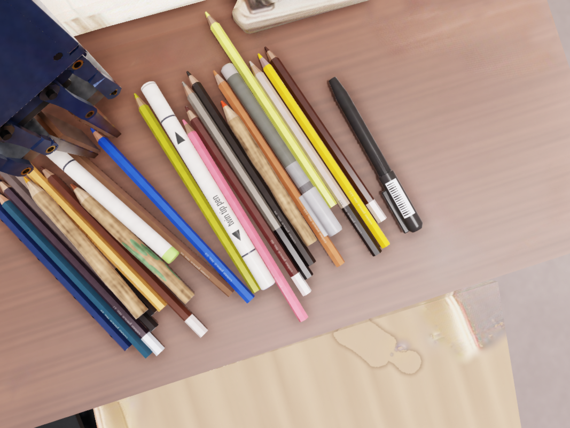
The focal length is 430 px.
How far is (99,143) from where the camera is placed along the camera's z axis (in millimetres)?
302

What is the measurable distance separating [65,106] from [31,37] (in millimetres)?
63

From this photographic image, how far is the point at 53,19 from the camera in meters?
0.17

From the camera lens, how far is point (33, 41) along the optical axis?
6.53 inches

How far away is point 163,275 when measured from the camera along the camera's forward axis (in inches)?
11.66

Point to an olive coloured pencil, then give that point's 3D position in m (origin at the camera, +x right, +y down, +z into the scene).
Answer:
(231, 249), at (-0.037, 0.024, 0.301)

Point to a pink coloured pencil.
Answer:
[251, 231]

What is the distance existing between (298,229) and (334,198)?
3.5cm

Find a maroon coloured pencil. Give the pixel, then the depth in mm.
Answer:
(250, 204), 302 mm

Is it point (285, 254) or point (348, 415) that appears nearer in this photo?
point (285, 254)

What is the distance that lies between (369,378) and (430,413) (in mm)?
95

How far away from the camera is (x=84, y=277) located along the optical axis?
0.30 metres

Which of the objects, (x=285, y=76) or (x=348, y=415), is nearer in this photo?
(x=285, y=76)

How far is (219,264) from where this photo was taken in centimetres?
30.1

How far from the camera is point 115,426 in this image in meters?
0.56

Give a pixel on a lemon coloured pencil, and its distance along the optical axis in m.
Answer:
(331, 202), 0.303 m

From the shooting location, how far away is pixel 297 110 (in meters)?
0.30

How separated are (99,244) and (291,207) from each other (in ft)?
0.45

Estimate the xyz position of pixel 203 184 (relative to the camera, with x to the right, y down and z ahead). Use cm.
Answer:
(-5.6, -2.0, 29.8)

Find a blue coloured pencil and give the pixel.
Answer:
(188, 230)

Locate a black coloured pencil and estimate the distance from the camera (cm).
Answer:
(194,84), 30.4 cm

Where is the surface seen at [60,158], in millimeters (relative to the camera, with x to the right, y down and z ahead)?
(-154, -38, 296)
